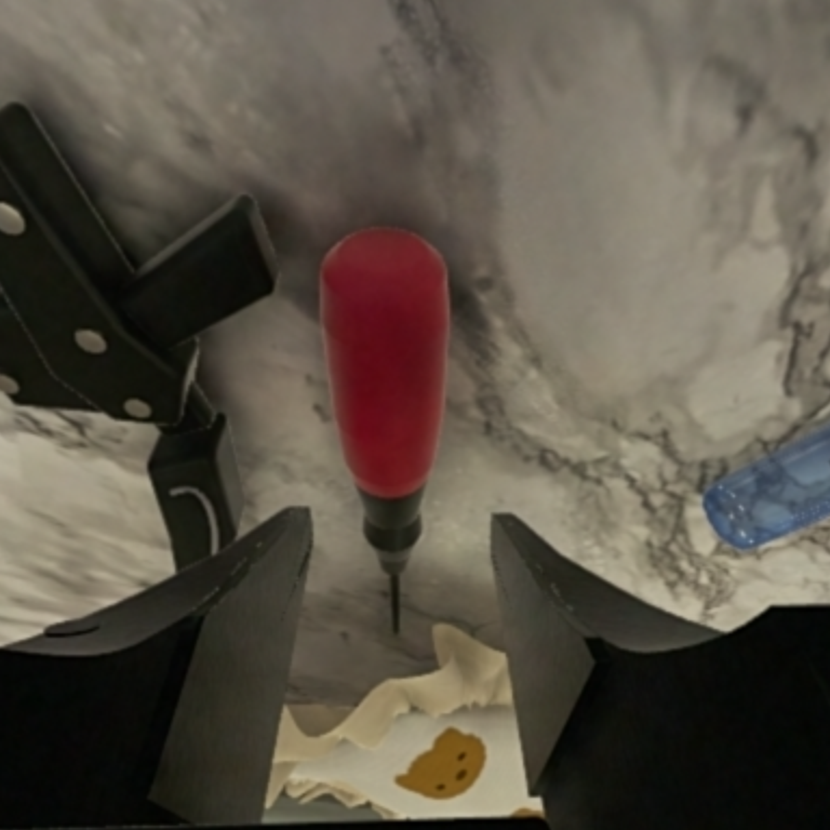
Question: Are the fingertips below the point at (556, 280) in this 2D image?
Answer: yes

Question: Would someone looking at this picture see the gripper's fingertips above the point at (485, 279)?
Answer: no

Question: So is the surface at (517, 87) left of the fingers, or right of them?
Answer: right

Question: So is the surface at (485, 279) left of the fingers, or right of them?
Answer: right

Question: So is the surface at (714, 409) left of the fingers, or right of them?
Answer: right

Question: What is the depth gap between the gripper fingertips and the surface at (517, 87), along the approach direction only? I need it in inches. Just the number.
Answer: 1

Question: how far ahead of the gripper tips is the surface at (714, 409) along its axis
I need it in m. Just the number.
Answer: 0.02

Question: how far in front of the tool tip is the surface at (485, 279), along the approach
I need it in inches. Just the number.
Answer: 1

